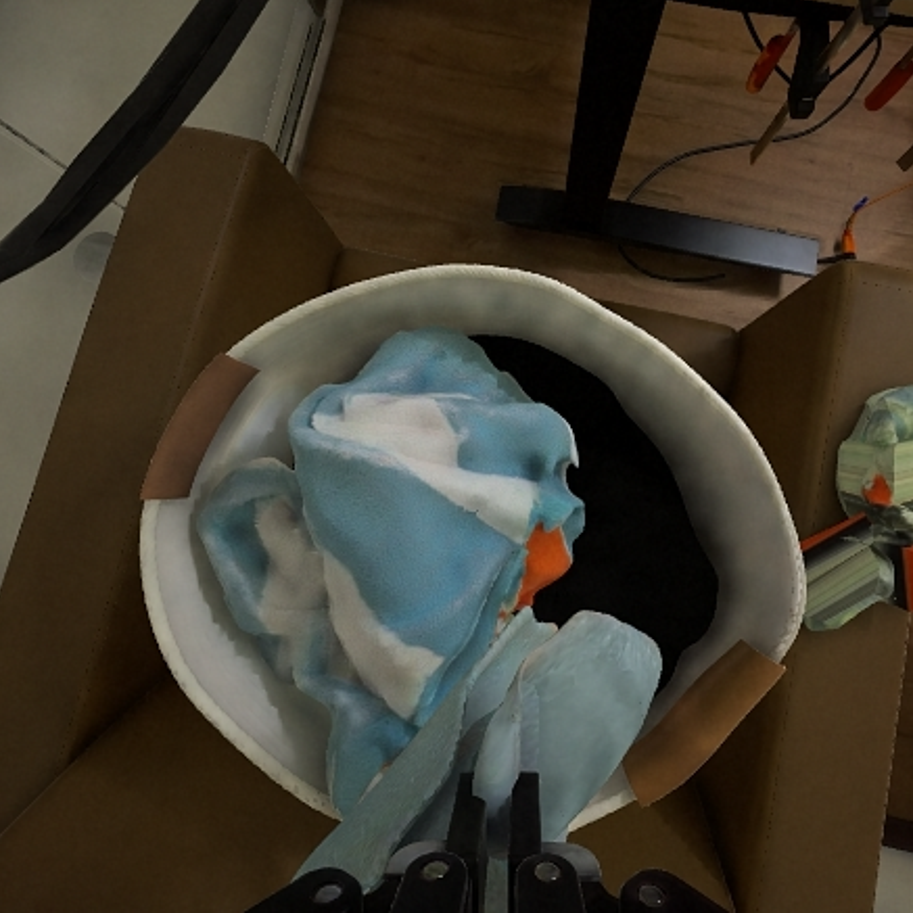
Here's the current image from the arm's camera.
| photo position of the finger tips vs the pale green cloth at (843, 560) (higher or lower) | Lower. |
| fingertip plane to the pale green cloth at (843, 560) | 285 millimetres. |
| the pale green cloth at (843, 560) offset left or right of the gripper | Right 254 millimetres. |
